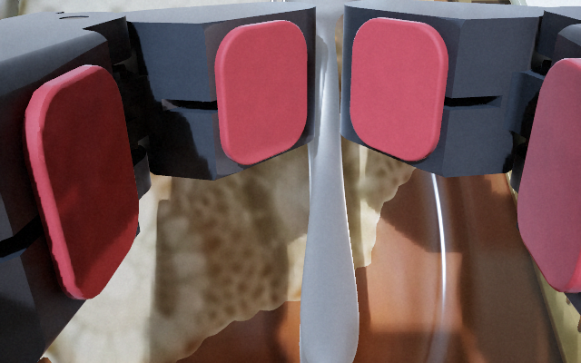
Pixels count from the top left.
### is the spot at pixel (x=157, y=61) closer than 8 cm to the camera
no

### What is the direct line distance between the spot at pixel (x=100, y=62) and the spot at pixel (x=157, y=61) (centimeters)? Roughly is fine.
I get 3 cm.

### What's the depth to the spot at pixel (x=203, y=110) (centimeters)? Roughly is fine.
12 cm.

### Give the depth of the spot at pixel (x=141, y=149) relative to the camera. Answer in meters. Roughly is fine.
That's 0.12 m.

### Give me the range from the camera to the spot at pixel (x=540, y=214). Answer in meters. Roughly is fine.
It's about 0.08 m away.

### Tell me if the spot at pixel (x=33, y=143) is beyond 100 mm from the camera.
no

